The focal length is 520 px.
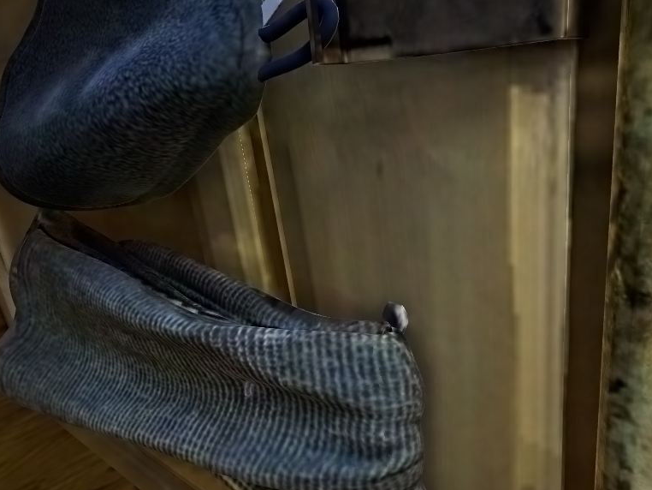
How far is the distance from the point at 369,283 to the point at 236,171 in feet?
0.324

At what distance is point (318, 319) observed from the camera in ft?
0.752

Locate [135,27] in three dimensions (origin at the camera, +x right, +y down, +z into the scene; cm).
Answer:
(-8.4, -9.7, 25.1)

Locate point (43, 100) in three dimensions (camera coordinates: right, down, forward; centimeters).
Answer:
(-15.2, -7.8, 30.6)

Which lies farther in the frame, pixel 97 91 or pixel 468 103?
pixel 97 91

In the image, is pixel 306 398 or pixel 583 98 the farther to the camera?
pixel 306 398

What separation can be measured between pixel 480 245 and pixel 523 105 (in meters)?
0.050

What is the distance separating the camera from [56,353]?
364 millimetres

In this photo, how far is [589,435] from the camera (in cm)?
18.9

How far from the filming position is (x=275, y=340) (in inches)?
8.67

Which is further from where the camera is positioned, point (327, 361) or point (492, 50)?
point (327, 361)

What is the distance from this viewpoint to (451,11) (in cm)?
15.3

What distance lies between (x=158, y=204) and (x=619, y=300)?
0.973ft

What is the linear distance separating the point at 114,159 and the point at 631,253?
0.225 metres

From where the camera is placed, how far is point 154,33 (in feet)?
0.756

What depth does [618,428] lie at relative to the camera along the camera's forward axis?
150 mm

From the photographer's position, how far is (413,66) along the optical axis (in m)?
0.181

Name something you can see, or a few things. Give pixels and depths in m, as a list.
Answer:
- blue pot holder [97, 128]: 0.245 m
- gray towel [192, 363]: 0.261 m
